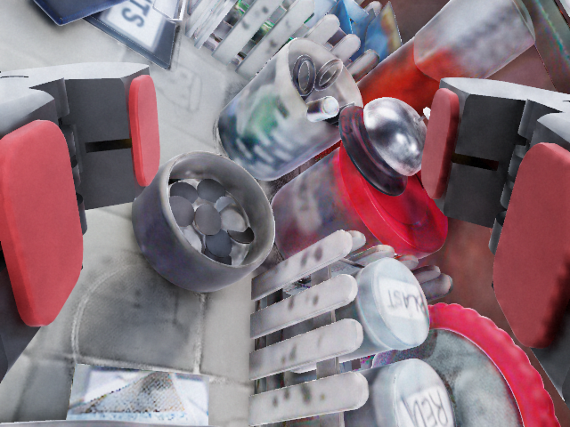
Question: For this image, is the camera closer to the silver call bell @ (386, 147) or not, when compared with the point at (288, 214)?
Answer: yes

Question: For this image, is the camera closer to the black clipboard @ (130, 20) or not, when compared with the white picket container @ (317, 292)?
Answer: no

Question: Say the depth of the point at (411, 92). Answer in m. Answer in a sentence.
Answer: The z-distance from the camera to the point at (411, 92) is 0.395 metres.

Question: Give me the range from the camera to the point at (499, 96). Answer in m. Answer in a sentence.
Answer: From the lens, the point at (499, 96) is about 0.119 metres away.

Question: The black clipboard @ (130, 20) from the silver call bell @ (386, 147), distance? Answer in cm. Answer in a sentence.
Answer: The Euclidean distance from the black clipboard @ (130, 20) to the silver call bell @ (386, 147) measures 24.5 centimetres.

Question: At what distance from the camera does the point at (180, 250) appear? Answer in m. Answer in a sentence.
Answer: The range from the camera to the point at (180, 250) is 0.270 metres.

